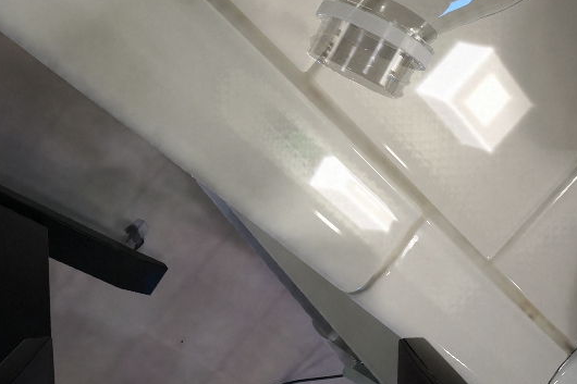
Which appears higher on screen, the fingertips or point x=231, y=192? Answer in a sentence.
In the image, point x=231, y=192 appears higher than the fingertips.
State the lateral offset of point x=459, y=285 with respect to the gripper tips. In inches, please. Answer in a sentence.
I'd say 3.5 inches to the right.
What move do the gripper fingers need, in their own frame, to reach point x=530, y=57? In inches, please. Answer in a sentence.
It needs 4.0 inches to the right, 3.4 inches up and 1.7 inches forward.
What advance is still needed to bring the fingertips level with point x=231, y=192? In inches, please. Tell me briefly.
0.8 inches along the approach axis.
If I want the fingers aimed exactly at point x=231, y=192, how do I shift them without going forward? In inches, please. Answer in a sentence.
Correction is 0.1 inches to the right and 1.7 inches up.
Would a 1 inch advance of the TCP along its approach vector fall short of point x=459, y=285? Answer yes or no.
yes
